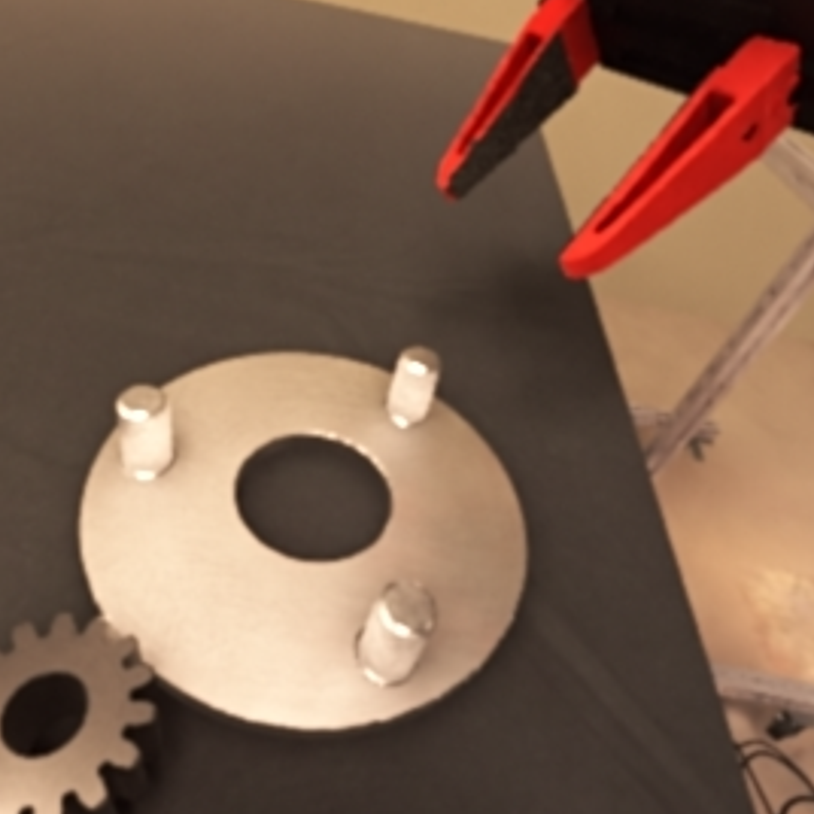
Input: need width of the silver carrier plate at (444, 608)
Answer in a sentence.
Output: To fit around the silver carrier plate at (444, 608), the fingers should spread 131 millimeters.
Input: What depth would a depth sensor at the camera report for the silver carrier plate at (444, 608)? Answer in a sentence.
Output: From where the picture was taken, the silver carrier plate at (444, 608) is about 165 millimeters away.
